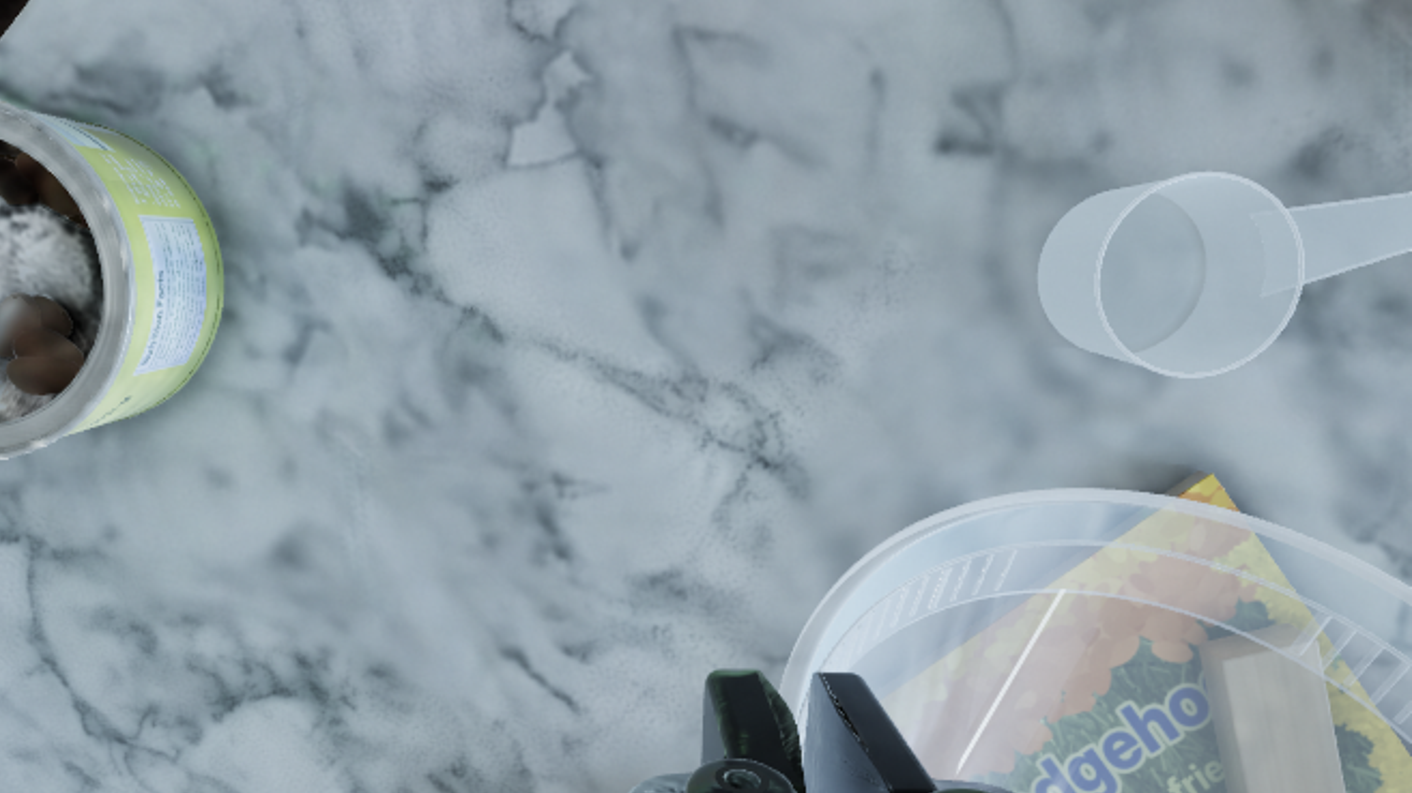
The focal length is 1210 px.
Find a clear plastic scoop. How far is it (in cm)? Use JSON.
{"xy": [1183, 254], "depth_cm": 32.1}
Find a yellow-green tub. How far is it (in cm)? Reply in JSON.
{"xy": [142, 362], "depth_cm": 30.1}
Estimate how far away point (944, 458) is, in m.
0.34
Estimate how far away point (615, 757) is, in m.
0.36
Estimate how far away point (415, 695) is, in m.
0.36
